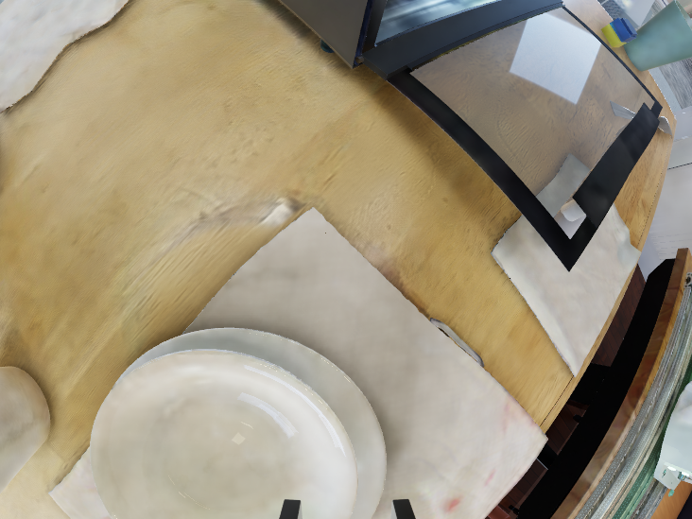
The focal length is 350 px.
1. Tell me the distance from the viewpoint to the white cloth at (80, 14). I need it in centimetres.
16.7
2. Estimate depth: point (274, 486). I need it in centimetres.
16.5
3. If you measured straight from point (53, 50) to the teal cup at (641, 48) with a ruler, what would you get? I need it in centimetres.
68.8
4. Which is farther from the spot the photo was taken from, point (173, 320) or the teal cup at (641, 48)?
teal cup at (641, 48)
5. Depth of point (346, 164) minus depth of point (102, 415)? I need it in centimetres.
9.0
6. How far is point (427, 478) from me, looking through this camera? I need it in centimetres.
20.0
